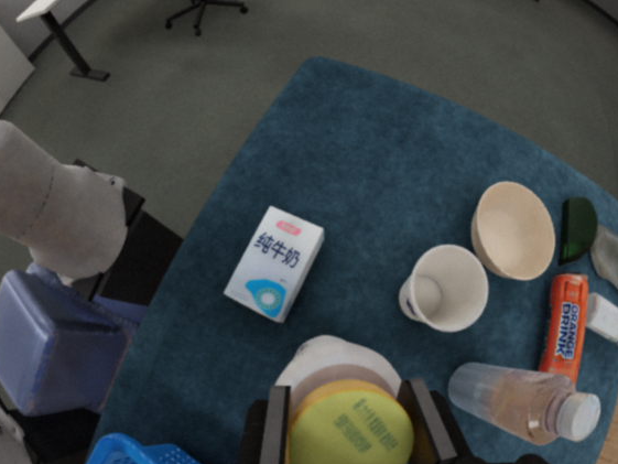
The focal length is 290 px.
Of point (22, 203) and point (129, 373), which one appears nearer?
point (22, 203)

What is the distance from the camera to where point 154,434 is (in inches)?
10.73

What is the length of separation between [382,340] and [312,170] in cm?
22.4

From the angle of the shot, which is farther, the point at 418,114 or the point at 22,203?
the point at 418,114

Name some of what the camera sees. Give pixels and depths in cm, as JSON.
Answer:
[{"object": "clear bottle", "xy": [519, 408], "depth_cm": 14.9}, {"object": "beige bowl", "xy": [505, 243], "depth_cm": 32.4}, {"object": "paper cup", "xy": [451, 286], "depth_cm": 29.1}, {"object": "milk carton", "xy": [260, 282], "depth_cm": 28.9}]

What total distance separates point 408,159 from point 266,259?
23.0 cm

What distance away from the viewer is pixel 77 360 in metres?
0.357

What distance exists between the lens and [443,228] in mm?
341

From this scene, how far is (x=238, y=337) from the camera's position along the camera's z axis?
0.312 metres

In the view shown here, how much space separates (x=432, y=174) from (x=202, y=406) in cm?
40.8

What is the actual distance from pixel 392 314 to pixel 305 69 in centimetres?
39.3

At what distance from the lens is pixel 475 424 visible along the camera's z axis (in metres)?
0.262

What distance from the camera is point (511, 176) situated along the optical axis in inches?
14.15

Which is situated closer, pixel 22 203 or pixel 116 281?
pixel 22 203

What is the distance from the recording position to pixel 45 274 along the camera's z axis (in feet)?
1.315

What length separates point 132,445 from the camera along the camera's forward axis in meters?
0.178

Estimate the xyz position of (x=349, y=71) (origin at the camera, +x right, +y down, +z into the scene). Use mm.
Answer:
(68, -263, 431)

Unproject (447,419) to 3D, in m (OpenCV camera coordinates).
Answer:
(0.045, 0.061, 0.075)
